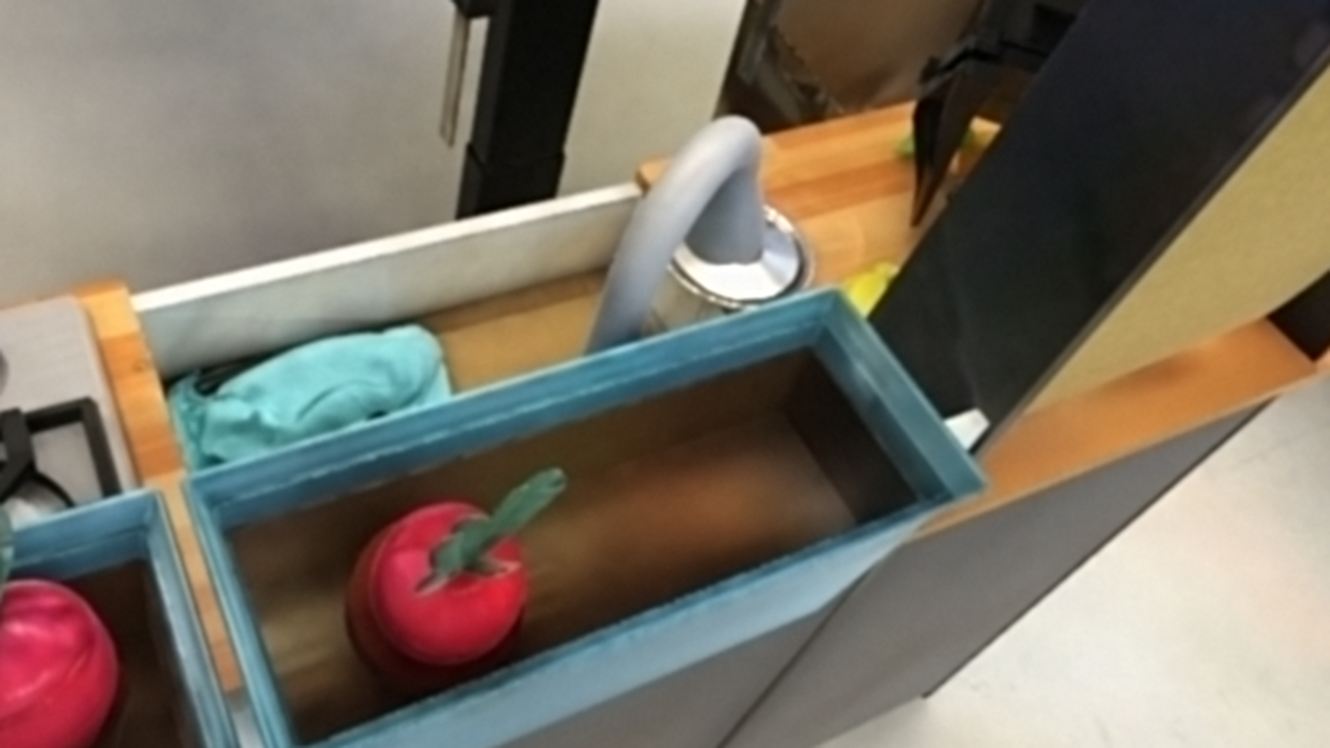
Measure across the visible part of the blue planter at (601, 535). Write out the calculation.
Actual size ≈ 26.4 cm
Edges: (232, 655), (946, 424)
Apparent size = √((946 - 232)² + (655 - 424)²) = 750 px
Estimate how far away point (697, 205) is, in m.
0.403
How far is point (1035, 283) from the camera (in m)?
0.456
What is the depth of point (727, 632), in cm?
43.5
